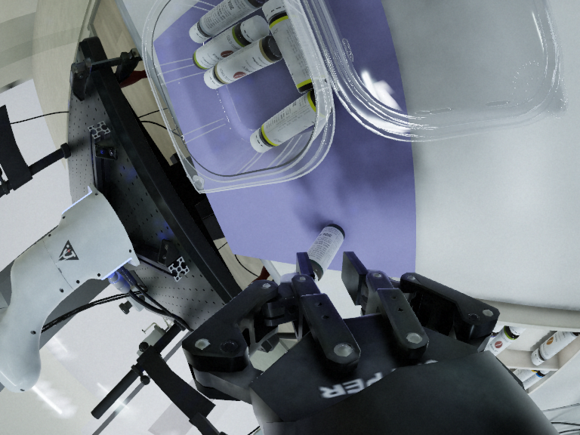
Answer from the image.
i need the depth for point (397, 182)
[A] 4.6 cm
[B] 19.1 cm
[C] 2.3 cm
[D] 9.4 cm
B
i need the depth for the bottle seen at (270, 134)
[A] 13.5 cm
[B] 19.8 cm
B
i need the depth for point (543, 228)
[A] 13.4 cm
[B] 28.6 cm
A
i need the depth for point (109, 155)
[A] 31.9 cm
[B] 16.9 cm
A
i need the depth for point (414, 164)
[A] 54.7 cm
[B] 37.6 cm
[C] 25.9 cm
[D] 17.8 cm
D
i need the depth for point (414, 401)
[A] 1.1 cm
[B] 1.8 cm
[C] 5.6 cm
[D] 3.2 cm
D
